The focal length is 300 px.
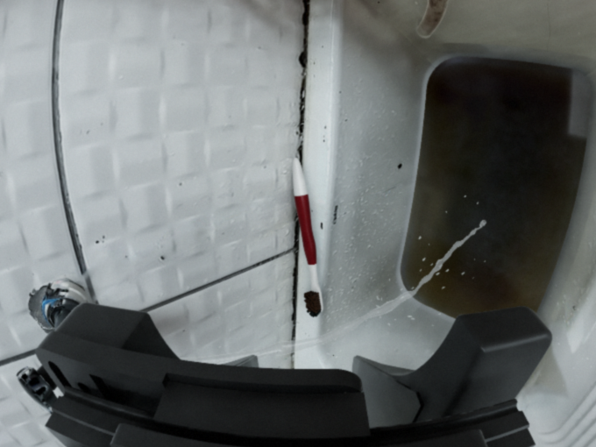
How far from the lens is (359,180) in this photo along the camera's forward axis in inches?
12.50

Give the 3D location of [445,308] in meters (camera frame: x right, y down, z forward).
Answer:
(0.234, 0.138, 0.426)

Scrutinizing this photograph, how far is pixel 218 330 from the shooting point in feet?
0.977

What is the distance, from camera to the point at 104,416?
35mm

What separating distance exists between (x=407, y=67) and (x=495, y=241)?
0.851ft

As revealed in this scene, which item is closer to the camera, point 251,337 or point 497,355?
point 497,355

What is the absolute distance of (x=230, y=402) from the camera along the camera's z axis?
3.6 centimetres

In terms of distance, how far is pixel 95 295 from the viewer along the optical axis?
193mm

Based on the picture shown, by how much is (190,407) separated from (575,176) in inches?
16.58

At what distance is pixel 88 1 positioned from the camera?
0.407 feet

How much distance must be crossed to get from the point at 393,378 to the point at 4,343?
0.857 ft

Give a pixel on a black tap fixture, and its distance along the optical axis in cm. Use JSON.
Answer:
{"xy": [31, 387], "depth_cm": 10.0}

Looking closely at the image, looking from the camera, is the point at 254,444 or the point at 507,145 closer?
the point at 254,444

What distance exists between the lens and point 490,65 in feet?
0.949

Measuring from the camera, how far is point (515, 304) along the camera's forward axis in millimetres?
342

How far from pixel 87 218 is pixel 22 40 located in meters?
0.131

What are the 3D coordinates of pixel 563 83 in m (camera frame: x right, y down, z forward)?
(0.316, -0.165, 0.230)

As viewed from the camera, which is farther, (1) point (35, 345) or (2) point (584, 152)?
(2) point (584, 152)
